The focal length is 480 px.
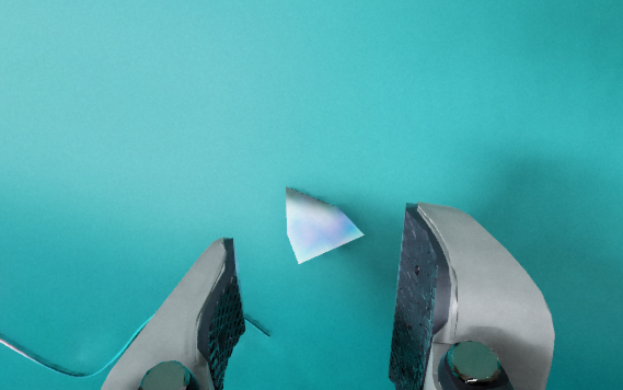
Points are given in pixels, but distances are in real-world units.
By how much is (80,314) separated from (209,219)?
6.4 cm

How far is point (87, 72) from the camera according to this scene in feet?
0.507

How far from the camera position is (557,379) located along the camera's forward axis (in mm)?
183

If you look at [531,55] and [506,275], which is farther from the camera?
[531,55]

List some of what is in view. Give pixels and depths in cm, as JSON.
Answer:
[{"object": "white angular scrap", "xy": [332, 229], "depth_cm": 16.6}]

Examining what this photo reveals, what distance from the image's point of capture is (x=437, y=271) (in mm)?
85

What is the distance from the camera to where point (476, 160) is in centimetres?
16.0

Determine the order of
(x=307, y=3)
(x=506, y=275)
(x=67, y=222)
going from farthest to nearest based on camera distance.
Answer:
(x=67, y=222), (x=307, y=3), (x=506, y=275)

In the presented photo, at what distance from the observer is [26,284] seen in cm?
17.7

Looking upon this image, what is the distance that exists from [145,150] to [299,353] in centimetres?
9.3

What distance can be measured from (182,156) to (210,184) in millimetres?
13

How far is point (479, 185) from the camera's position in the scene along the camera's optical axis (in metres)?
0.163

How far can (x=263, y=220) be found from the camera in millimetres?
168

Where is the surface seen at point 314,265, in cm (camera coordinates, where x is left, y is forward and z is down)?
(-0.1, 17.2, 2.5)

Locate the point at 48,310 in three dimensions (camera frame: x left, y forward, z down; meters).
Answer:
(0.098, 0.179, 0.043)

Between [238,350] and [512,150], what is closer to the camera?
[512,150]

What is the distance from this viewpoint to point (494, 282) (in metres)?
0.082

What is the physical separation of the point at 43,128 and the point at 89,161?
0.059 ft
